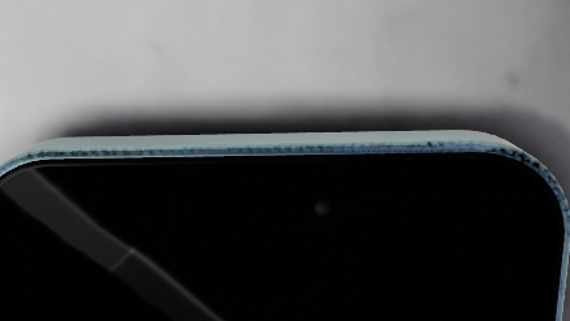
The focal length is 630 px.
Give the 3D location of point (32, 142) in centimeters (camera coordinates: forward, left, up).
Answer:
(8.2, 3.4, 0.2)

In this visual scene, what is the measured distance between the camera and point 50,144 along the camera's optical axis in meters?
0.073

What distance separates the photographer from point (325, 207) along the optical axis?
72 millimetres

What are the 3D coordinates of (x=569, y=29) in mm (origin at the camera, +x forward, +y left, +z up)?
(81, -35, 16)

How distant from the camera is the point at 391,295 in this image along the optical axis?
0.075 metres

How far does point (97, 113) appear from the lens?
0.081 meters

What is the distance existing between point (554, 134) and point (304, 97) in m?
0.033

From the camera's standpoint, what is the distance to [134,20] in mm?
79

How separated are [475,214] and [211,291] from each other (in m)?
0.032

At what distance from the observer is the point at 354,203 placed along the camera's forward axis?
7.2 cm

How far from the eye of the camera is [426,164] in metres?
0.071

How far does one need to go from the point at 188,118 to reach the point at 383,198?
0.090ft

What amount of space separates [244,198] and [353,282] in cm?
1.6

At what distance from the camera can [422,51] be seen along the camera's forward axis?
8.1 cm

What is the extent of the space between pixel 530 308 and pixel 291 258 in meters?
0.029

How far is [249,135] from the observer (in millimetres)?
76

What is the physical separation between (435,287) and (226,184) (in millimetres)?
28

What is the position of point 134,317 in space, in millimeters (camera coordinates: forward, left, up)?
(76, 18, -19)
